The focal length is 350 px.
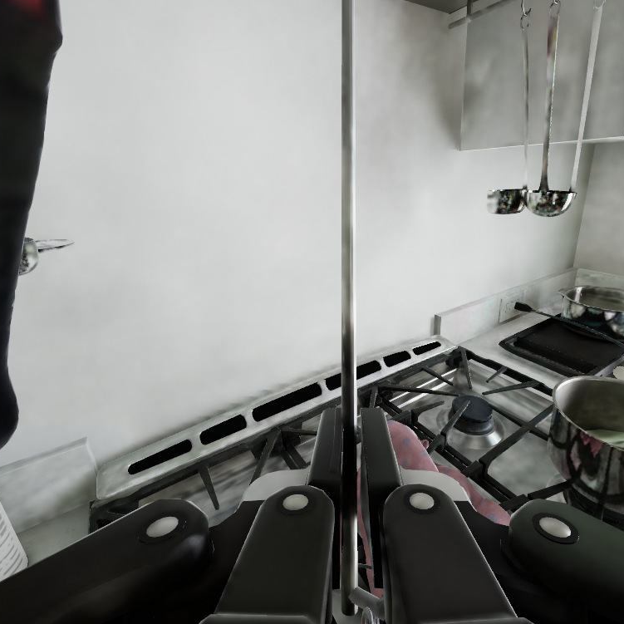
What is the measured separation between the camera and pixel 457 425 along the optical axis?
2.176ft

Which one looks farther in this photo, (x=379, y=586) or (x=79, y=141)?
(x=79, y=141)

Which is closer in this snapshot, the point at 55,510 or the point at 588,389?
the point at 588,389

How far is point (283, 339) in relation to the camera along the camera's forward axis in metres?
0.691

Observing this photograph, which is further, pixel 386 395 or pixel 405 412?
pixel 386 395

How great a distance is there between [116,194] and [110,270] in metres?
0.105

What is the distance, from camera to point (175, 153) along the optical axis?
0.509 meters

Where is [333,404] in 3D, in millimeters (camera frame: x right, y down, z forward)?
(48, 174, 676)

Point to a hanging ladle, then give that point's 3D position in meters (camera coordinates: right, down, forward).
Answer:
[534, 198], at (0.372, -0.188, 0.528)

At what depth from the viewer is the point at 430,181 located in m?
0.746

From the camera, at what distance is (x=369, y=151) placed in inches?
25.63

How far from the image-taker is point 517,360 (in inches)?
32.86

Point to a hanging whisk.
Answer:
(348, 174)

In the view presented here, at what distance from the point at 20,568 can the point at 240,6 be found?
0.797 metres

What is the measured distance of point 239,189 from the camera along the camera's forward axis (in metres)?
0.564

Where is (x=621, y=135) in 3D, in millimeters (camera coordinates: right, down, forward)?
(500, -283, 490)

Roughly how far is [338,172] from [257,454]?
1.711ft

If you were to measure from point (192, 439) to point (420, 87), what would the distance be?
0.779m

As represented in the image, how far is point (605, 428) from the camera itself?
51.9cm
